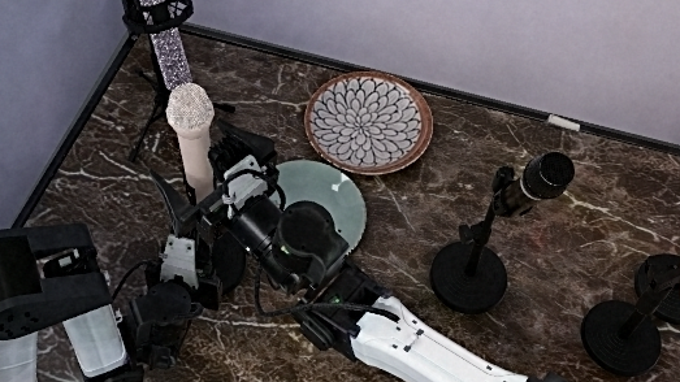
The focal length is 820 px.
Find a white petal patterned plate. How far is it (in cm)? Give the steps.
Position in the image: (388, 107)
Edges: (304, 123), (432, 123)
Size in the image = 432 − 304 = 128 px
True size ≈ 21.7 cm
Depth = focal length × true size ÷ size in the image = 820 × 21.7 ÷ 128 = 139.0 cm
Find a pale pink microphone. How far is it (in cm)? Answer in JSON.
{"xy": [194, 111], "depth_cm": 83.9}
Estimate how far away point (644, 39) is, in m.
1.248
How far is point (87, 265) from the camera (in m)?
0.870
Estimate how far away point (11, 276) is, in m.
0.791
